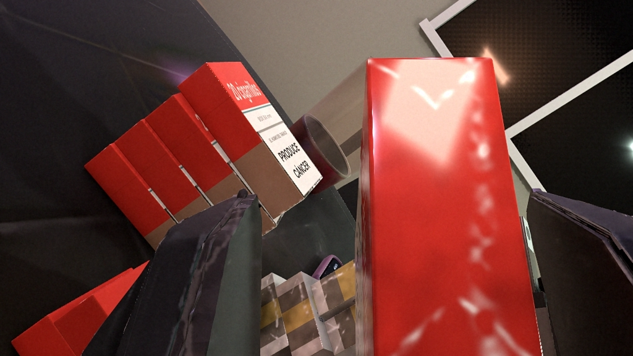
Going straight from the point at (26, 213) to the cigarette pack seen at (444, 272) covers 9.0 inches.
In camera coordinates, the cigarette pack seen at (444, 272) has a depth of 3.0 inches.
In terms of distance to the camera, between the point at (26, 213) and the point at (429, 94) the larger belongs to the point at (26, 213).
The real-world distance between the point at (73, 218) and the point at (423, 201) is approximately 9.2 inches.
